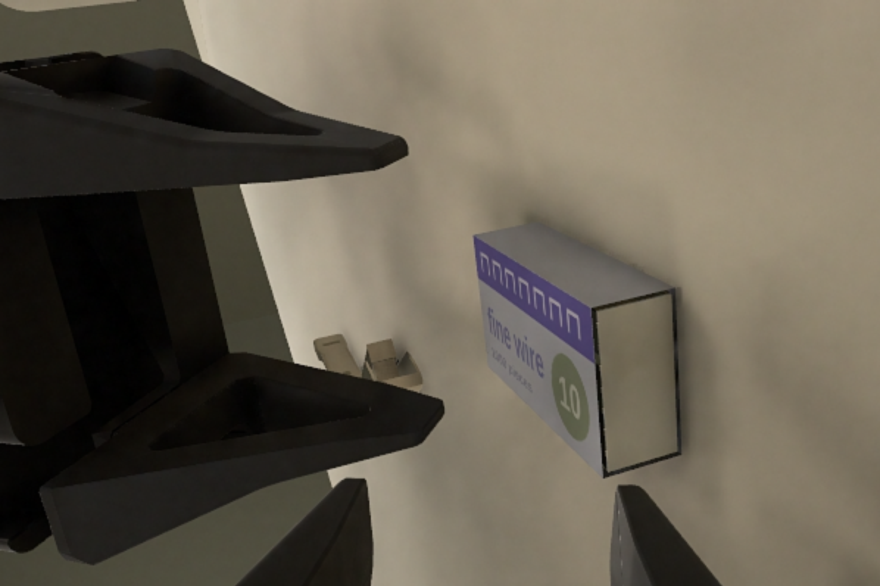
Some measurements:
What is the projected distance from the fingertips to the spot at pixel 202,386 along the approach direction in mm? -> Around 86 millimetres
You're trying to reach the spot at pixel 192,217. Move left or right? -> Left
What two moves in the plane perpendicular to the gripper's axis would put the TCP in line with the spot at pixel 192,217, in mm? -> 79 millimetres to the left / 12 millimetres down
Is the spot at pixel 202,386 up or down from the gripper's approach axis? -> Down
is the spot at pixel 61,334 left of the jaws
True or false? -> True
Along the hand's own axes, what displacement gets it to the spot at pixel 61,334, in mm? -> 91 millimetres to the left / 17 millimetres down / 65 millimetres forward
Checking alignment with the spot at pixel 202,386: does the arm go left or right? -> Left
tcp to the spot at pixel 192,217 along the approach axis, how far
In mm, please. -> Around 112 millimetres
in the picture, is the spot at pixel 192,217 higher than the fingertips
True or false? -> True
